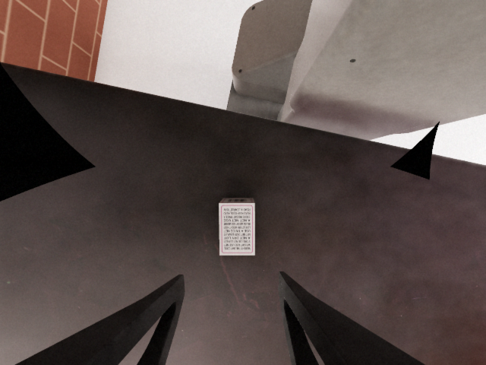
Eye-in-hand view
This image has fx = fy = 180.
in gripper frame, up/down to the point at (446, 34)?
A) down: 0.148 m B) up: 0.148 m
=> B) up: 0.148 m
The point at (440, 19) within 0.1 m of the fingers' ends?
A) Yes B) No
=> B) No
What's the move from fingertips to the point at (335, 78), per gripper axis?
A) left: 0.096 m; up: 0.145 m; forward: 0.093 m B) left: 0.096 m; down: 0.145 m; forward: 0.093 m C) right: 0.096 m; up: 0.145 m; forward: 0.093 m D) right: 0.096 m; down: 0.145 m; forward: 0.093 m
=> C) right: 0.096 m; up: 0.145 m; forward: 0.093 m
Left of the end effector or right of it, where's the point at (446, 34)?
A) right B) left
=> A) right
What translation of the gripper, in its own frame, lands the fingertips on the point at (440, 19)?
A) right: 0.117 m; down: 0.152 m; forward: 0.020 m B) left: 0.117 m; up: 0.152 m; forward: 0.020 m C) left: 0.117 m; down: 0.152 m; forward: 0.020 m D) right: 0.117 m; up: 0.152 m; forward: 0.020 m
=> D) right: 0.117 m; up: 0.152 m; forward: 0.020 m
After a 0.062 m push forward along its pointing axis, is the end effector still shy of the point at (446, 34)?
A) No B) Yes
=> A) No
